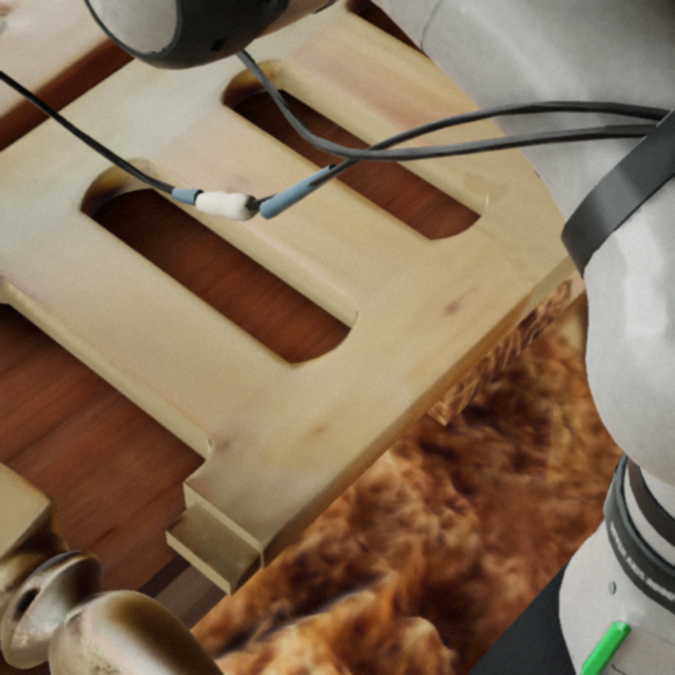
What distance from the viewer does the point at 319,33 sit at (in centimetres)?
125.2

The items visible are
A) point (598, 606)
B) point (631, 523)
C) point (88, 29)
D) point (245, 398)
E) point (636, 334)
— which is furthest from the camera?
point (88, 29)

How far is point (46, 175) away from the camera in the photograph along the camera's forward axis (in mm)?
1150

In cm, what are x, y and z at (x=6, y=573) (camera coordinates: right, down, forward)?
(-19.6, 13.9, 89.3)

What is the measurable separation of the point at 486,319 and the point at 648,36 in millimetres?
467

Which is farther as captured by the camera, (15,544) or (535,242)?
(535,242)

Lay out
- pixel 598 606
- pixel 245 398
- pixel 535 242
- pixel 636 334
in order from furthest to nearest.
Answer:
1. pixel 535 242
2. pixel 245 398
3. pixel 598 606
4. pixel 636 334

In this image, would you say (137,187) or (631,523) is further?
(137,187)

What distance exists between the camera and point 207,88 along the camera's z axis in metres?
1.210

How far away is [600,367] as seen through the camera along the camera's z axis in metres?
0.609

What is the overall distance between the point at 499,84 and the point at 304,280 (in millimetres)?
474

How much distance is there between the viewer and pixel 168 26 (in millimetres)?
703

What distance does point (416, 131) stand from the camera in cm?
69.8

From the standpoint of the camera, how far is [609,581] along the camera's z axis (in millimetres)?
842

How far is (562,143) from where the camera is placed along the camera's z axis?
637 millimetres

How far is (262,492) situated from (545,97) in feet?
1.391

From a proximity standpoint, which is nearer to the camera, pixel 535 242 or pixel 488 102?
pixel 488 102

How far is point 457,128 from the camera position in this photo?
1.187 meters

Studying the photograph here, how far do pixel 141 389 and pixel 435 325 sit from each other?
0.690 feet

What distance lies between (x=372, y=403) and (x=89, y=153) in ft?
1.040

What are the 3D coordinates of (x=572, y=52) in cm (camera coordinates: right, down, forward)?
(9.7, -11.8, 62.5)

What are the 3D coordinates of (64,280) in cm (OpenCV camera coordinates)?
(-19.6, -4.1, 108.8)

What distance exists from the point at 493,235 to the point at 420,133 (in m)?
0.431
